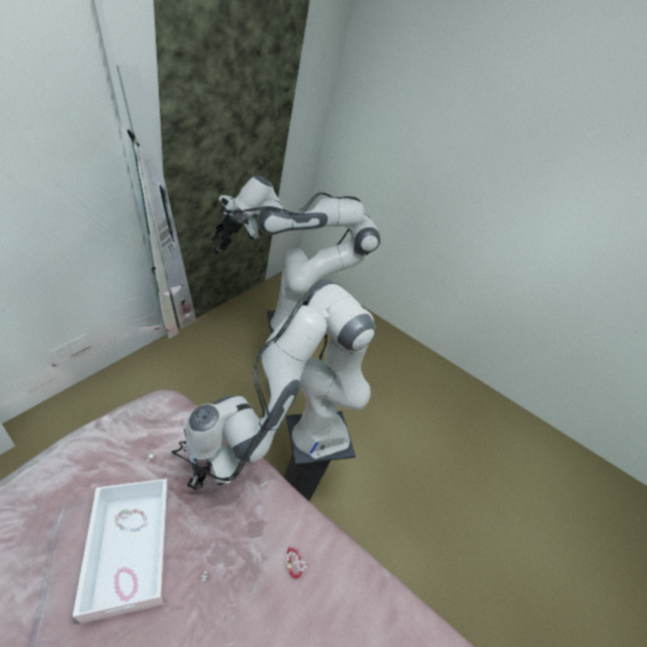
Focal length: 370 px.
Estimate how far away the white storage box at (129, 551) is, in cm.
89.4
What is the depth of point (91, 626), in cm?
89.3
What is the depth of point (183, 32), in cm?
138.5
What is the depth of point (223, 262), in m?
2.351
